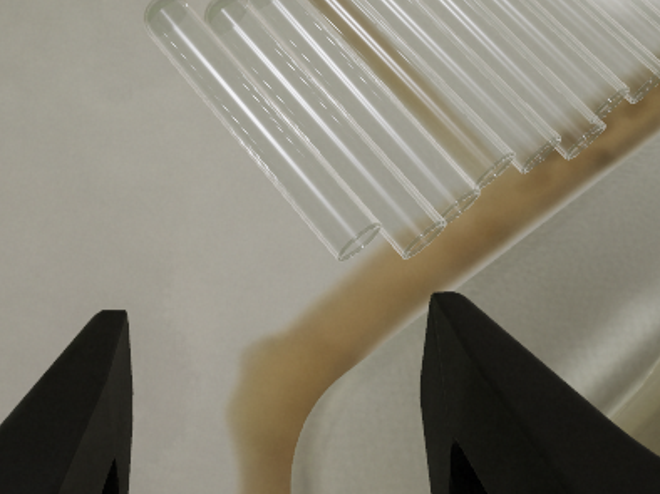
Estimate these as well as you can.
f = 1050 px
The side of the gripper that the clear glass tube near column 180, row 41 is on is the left.
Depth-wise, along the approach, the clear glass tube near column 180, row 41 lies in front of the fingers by 12 centimetres.
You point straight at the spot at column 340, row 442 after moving 2 centimetres right and 7 centimetres down.
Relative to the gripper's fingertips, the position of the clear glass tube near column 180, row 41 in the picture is higher.
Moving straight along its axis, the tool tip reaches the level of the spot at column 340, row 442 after 5 centimetres.
